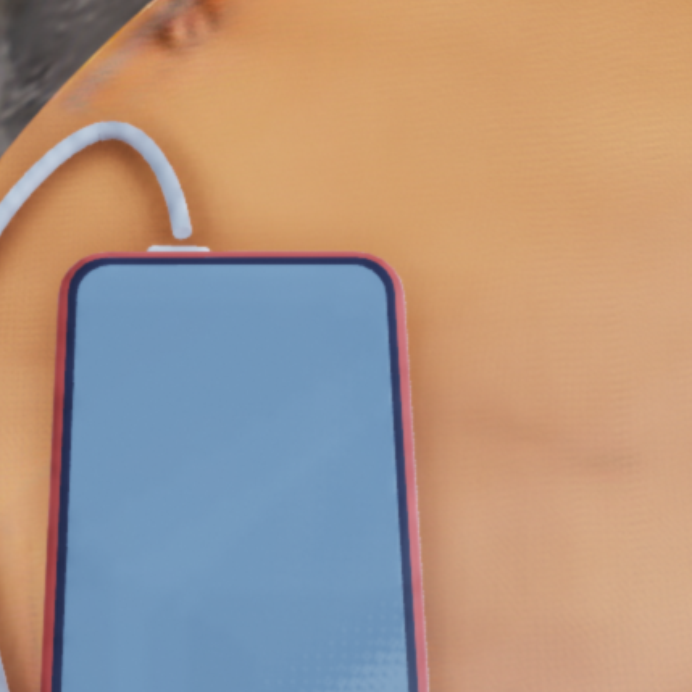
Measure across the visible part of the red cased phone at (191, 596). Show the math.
Actual size ~ 7.7 cm
Endpoints: (45, 596), (422, 596)
Apparent size = 422 - 45 = 377 px
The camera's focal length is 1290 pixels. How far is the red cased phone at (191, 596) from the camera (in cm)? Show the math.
Depth = focal length * actual size / apparent size = 1290 * 7.7 / 377 = 26.3 cm
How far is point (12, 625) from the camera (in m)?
0.302
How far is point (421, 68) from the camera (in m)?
0.358
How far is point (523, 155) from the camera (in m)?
0.348
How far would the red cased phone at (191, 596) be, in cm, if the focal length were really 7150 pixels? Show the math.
Depth = focal length * actual size / apparent size = 7150 * 7.7 / 377 = 146.0 cm
